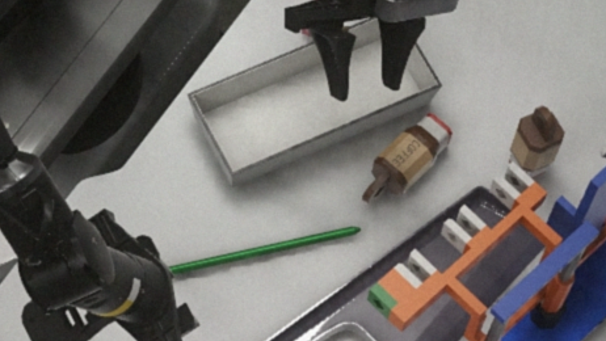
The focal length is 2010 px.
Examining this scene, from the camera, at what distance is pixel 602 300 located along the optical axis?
1.97 meters

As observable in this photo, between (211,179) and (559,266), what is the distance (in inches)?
15.95

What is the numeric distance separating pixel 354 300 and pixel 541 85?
0.32m

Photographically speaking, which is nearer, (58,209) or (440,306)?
(58,209)

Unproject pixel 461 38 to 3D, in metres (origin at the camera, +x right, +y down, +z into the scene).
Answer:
(0.164, -0.137, 2.100)

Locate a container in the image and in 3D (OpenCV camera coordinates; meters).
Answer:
(398, 180), at (0.094, 0.010, 1.983)

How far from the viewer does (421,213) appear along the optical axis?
2.01 m

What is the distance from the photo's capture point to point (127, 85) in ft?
7.84

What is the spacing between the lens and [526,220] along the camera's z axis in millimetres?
1844

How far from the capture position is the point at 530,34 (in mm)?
2107

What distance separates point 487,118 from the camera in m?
2.06

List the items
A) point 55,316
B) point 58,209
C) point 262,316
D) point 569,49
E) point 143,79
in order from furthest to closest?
1. point 143,79
2. point 569,49
3. point 262,316
4. point 55,316
5. point 58,209

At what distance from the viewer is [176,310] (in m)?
1.76

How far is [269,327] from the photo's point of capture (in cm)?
194.7

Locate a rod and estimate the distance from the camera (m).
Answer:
(251, 252), 1.967 m

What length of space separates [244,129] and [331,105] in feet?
0.30

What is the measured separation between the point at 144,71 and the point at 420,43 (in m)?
0.49

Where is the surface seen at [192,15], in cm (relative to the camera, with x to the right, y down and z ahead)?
(-13.8, -19.4, 250.8)

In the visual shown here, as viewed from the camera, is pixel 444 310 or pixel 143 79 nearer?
pixel 444 310
